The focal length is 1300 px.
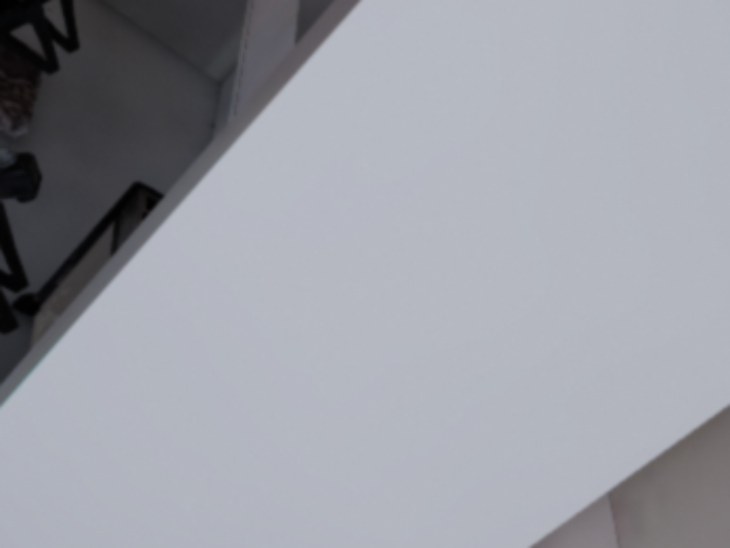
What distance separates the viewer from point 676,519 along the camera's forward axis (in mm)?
693

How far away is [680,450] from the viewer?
0.72 m

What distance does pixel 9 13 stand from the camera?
1328mm

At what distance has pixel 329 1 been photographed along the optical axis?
720mm

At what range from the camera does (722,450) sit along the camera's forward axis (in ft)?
2.28

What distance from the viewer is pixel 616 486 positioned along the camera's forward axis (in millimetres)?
748

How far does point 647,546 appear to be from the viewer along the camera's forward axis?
70.0 cm

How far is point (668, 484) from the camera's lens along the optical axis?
2.342 feet

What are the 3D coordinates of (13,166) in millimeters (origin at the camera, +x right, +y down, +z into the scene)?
(-264, -81, 967)

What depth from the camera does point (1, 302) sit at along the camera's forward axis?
39.79 inches

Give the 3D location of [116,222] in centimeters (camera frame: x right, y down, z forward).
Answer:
(-23.5, -4.8, 121.7)
